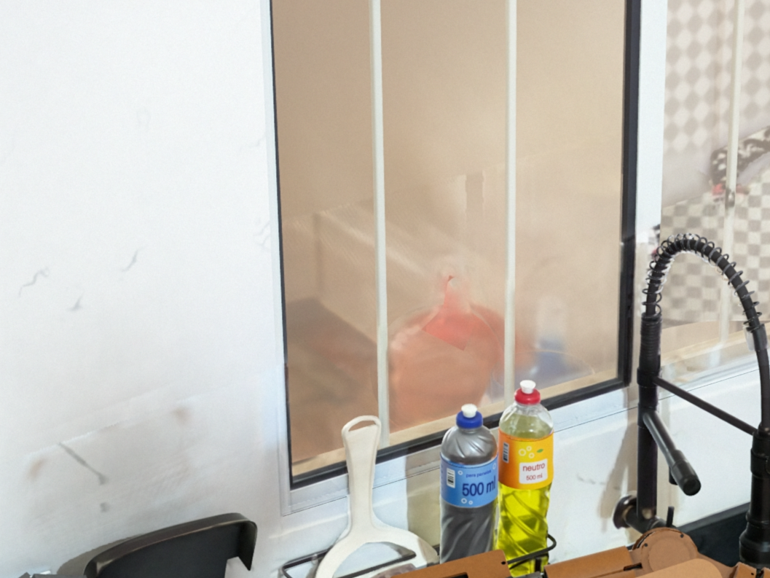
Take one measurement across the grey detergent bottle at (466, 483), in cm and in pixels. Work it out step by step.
True size: about 6.6 cm
Opposite edges: (440, 483), (498, 483)
Size in the image = 498 - 440 = 58 px
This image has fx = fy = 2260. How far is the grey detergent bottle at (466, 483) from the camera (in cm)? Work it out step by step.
Distance from the camera = focal length * true size / size in the image = 2260 * 6.6 / 58 = 257.2 cm
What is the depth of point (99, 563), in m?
2.348
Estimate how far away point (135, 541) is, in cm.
236.9
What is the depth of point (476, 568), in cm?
235.7
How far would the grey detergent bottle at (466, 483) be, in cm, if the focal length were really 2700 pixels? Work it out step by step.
Distance from the camera = focal length * true size / size in the image = 2700 * 6.6 / 58 = 307.2 cm
